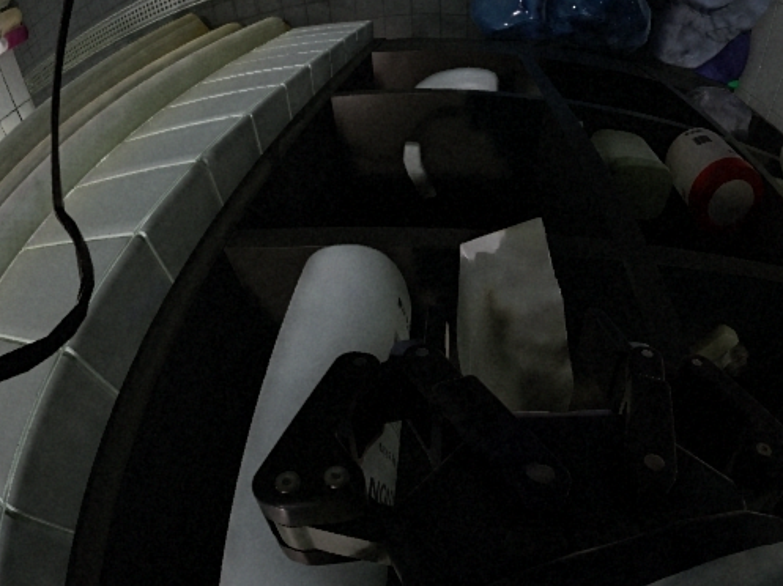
the spot at x=402, y=485 left or right of hand: Left.
end effector centering move for the spot at x=572, y=159: 7 cm right; 7 cm up.
fingertips to the spot at x=572, y=159 along approach axis: 16 cm.
the spot at x=402, y=485 offset from the gripper tips along pointing direction: 6 cm.
